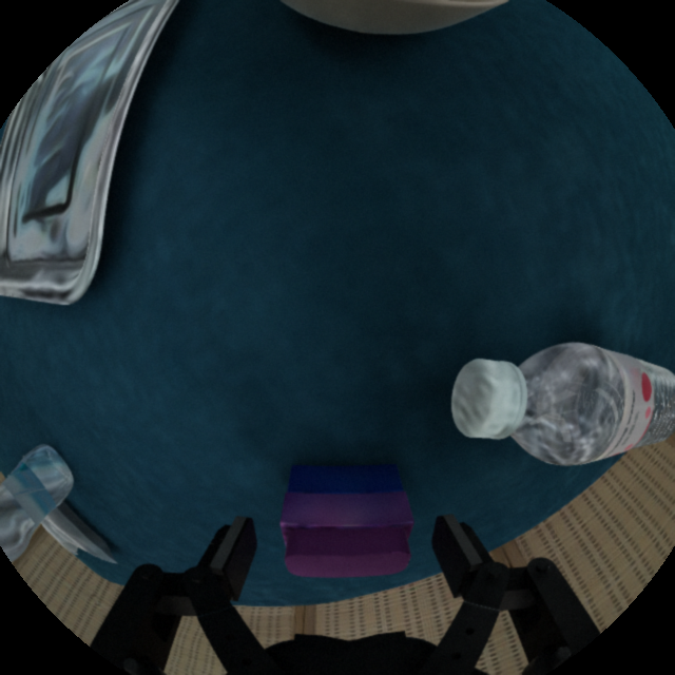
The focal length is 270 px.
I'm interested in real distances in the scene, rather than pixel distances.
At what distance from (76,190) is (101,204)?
0.053 meters

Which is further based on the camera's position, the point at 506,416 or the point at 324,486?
the point at 324,486

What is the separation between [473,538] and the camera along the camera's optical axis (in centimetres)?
8.4

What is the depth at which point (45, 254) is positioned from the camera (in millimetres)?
101

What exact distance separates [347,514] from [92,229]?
0.181m

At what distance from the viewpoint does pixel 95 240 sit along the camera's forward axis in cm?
8.7

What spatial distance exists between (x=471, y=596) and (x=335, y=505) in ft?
0.250

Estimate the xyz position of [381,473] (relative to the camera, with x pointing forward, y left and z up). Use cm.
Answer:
(13.6, -2.4, -7.4)

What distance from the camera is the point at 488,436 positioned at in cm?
8.8

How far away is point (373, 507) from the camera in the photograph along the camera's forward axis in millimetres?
112

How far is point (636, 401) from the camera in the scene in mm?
70

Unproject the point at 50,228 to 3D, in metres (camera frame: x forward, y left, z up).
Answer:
(0.096, 0.187, 0.071)

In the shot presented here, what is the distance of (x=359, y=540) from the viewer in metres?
0.096

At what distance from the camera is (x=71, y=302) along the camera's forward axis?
0.311 ft

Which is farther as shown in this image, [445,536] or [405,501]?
[405,501]
